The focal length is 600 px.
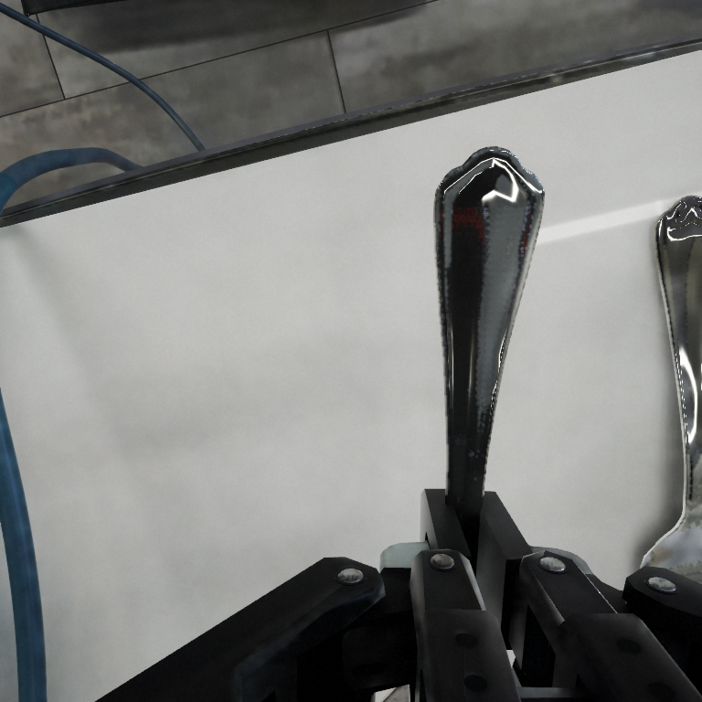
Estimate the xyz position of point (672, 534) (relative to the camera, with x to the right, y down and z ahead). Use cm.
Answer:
(13.2, 7.5, 24.7)

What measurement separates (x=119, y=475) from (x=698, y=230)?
250 mm

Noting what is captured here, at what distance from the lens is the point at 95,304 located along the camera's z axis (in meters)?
0.238

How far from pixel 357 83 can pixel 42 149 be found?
0.562m

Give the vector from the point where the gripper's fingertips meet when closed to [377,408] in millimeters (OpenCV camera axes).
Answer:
(-17, -23, 84)

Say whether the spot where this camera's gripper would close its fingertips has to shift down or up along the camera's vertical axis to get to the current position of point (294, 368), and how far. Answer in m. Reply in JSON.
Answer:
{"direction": "up", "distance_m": 0.040}

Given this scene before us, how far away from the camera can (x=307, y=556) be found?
0.873ft

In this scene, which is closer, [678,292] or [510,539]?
[510,539]

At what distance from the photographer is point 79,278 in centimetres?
23.5

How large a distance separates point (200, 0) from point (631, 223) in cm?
98.9

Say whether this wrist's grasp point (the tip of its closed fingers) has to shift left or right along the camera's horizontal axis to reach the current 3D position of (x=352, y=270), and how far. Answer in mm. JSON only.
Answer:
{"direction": "left", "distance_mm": 28}

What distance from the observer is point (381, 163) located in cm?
22.1

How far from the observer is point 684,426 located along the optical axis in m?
0.235

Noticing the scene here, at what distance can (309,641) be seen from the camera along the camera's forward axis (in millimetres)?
98

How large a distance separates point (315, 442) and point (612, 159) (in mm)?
158

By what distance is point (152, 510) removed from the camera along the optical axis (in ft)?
0.859

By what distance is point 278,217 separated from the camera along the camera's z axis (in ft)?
0.744

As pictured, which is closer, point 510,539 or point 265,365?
point 510,539

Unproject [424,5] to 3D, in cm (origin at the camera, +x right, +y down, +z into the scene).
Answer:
(12.0, -56.2, 97.8)

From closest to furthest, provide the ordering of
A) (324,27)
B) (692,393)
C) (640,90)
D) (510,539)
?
1. (510,539)
2. (640,90)
3. (692,393)
4. (324,27)

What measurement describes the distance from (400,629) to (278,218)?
0.521 feet

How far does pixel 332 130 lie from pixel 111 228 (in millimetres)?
103

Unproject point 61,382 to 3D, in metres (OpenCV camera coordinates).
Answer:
(-0.119, 0.013, 0.247)

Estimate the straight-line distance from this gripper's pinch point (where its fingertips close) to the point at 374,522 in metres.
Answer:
0.103

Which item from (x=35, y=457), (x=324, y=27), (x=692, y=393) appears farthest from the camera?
(x=324, y=27)

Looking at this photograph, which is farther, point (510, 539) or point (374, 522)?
point (374, 522)

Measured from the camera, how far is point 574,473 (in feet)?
0.828
